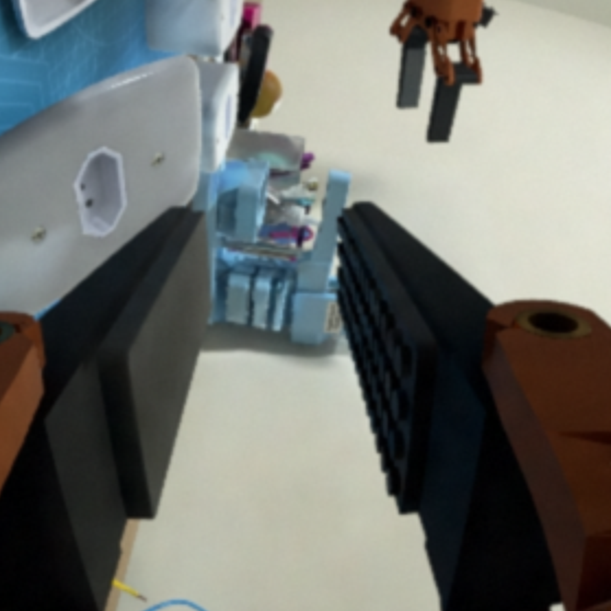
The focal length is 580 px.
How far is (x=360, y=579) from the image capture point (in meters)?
0.531

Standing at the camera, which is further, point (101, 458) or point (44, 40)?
point (44, 40)

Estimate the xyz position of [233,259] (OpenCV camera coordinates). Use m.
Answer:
(-0.083, -0.052, 0.661)

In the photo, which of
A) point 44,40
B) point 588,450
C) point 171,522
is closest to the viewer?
point 588,450

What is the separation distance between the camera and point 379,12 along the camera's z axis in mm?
1587

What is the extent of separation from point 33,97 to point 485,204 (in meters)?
0.875

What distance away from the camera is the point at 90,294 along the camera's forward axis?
2.42 inches

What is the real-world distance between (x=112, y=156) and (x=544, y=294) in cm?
76.3

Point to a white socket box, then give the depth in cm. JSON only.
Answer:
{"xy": [174, 9], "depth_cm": 30.6}

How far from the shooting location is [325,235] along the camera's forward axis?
1.990 ft

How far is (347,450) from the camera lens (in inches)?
24.77

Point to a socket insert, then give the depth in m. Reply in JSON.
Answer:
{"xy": [97, 182], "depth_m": 0.221}

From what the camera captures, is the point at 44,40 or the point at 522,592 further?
the point at 44,40

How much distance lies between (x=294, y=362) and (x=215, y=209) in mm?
225

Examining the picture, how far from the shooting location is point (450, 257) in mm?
863

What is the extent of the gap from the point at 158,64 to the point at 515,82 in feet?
4.536

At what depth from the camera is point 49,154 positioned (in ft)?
0.589

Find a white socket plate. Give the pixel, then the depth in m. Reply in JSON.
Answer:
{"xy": [163, 106], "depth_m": 0.216}

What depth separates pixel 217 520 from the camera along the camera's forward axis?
1.827 feet

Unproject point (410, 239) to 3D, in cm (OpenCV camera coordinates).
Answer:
(1.5, -0.9, 8.2)
